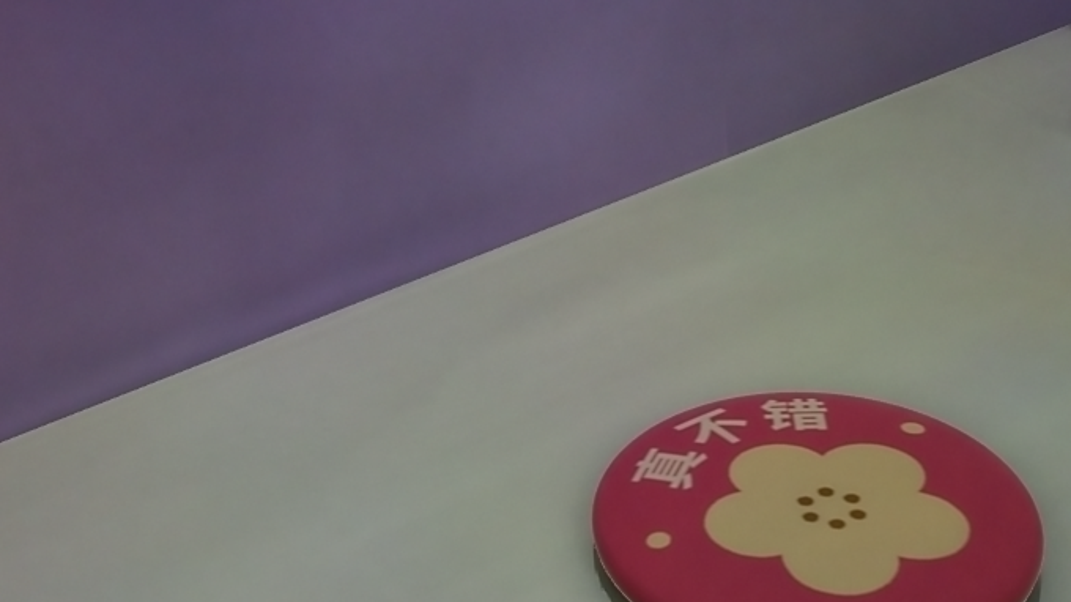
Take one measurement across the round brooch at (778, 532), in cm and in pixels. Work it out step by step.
Actual size ≈ 4.9 cm
Edge pixels: (592, 532), (1043, 532)
Apparent size = 1043 − 592 = 451 px
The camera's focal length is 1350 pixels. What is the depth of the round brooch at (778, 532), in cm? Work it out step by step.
Distance = focal length × actual size / apparent size = 1350 × 4.9 / 451 = 14.7 cm
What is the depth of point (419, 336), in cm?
22.1
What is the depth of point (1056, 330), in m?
0.195
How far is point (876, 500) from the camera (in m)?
0.156
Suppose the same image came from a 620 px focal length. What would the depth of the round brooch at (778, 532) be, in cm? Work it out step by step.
Distance = focal length × actual size / apparent size = 620 × 4.9 / 451 = 6.7 cm
